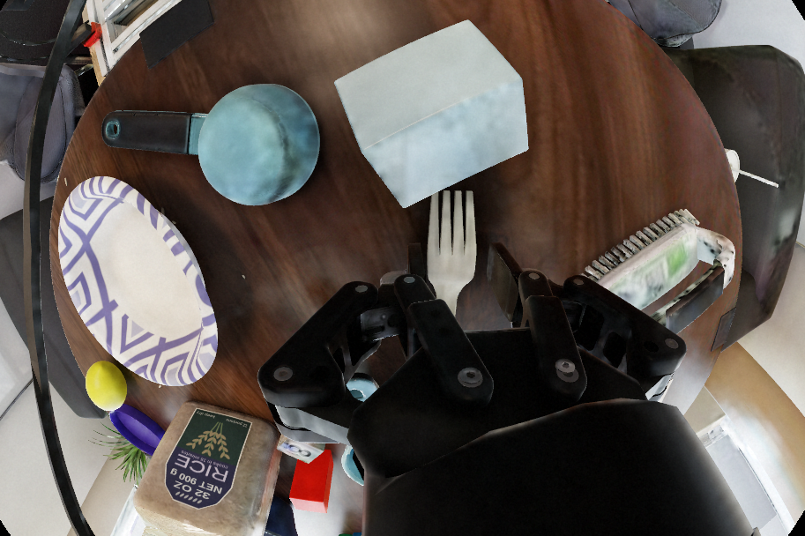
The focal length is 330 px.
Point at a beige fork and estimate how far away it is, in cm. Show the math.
Position in the image: (451, 280)
Edges: (426, 253), (476, 253)
Size in pixels = 476 - 426 = 50 px
Real size ~ 2.6 cm
Distance from the camera = focal length * real size / size in pixels = 330 * 2.6 / 50 = 17.2 cm
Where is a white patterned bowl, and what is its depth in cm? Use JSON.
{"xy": [130, 284], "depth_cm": 18.8}
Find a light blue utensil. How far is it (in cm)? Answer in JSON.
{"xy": [257, 130], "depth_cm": 11.7}
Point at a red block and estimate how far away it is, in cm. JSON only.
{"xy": [308, 495], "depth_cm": 22.1}
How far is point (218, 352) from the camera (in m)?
0.216
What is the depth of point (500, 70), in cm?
7.8
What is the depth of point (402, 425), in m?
0.067
